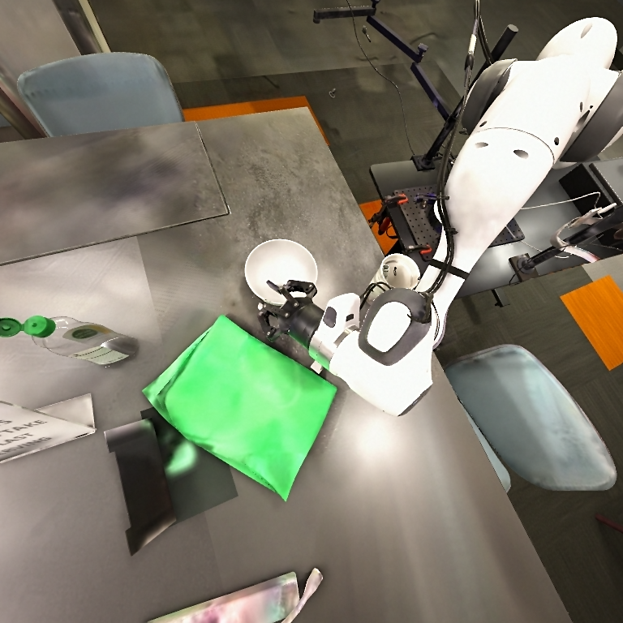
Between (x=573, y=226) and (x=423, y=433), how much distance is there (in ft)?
2.518

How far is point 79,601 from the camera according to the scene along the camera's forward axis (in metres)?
0.448

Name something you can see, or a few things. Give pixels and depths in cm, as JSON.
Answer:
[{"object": "green folded cloth", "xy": [276, 401], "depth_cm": 56.3}, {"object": "clear plastic bottle", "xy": [63, 334], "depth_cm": 40.0}, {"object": "white paper sign", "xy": [53, 426], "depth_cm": 45.5}]

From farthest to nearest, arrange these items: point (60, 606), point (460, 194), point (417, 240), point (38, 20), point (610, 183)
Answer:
point (38, 20)
point (610, 183)
point (417, 240)
point (60, 606)
point (460, 194)

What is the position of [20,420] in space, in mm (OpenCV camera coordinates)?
(-449, 168, 406)

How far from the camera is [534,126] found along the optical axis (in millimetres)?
300

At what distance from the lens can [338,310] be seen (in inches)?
15.48

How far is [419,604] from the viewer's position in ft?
1.697

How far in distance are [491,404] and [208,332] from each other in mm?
994

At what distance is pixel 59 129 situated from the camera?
97.4 cm

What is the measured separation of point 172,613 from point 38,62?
223.8 cm

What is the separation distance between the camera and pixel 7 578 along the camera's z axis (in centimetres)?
44.4

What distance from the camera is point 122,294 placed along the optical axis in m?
0.618

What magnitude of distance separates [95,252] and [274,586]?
0.803 meters

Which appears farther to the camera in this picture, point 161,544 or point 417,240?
point 417,240

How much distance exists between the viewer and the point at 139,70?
0.983 metres

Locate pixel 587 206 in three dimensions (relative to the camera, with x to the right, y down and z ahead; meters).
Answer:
(1.145, -0.435, 1.090)

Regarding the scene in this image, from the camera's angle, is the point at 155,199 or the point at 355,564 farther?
the point at 155,199
